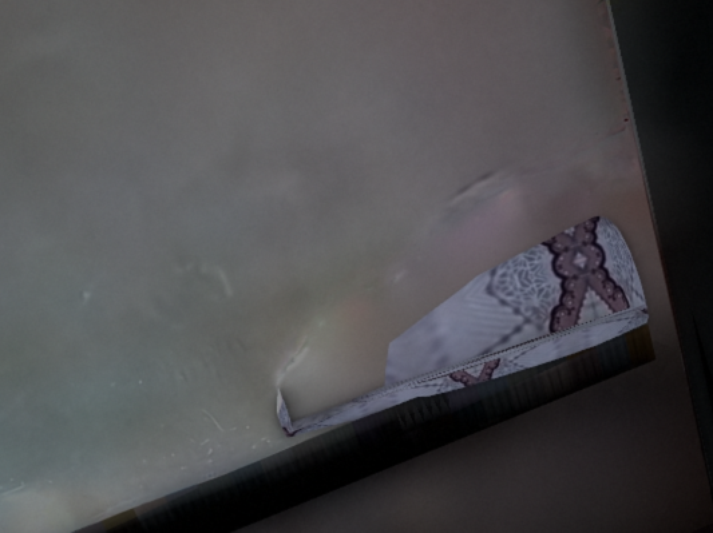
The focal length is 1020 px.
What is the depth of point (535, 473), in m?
1.822
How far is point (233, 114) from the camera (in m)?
1.524
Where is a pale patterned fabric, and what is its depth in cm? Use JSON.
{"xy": [575, 313], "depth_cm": 171.2}
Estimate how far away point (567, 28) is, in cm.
158.7
